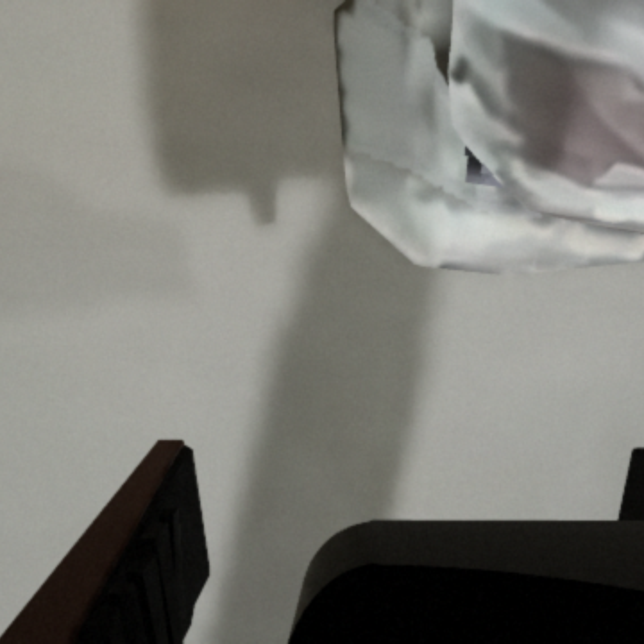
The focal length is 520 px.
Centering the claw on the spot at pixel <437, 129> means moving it 25 mm right and 64 mm up.
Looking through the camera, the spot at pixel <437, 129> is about 227 mm away.
